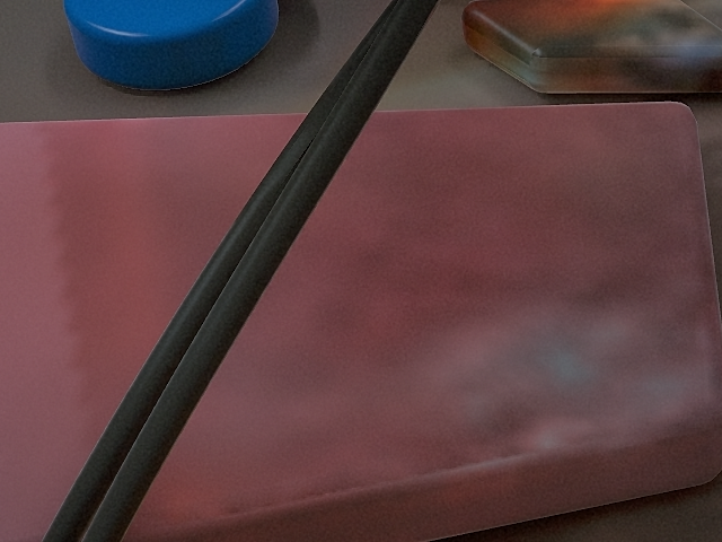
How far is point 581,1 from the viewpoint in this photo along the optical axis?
0.39m

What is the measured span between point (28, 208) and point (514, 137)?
0.12 metres

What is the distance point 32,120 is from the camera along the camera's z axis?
40.1cm

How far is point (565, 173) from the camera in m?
0.32

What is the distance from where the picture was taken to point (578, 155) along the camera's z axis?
1.074 ft

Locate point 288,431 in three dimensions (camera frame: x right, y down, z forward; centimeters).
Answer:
(-1.4, 3.2, 27.6)

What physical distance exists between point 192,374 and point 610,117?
0.15m

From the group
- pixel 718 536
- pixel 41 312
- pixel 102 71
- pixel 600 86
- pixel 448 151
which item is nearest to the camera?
pixel 718 536

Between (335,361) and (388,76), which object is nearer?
(388,76)

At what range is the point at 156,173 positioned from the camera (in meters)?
0.34

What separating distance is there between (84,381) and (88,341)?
1.1 cm

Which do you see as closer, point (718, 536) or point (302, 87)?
point (718, 536)

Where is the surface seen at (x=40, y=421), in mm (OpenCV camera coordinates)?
(-65, 30, 284)

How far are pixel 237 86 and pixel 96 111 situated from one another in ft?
0.13

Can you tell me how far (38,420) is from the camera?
0.28 meters

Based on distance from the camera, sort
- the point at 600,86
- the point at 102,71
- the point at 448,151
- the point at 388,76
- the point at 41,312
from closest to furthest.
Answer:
1. the point at 388,76
2. the point at 41,312
3. the point at 448,151
4. the point at 600,86
5. the point at 102,71

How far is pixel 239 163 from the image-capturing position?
33.8 cm

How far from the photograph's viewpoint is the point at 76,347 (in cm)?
29.8

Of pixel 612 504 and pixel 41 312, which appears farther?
pixel 41 312

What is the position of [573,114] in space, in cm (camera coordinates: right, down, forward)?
(5.1, -3.8, 33.8)

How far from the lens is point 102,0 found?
40.5cm

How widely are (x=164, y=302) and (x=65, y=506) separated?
0.241 feet
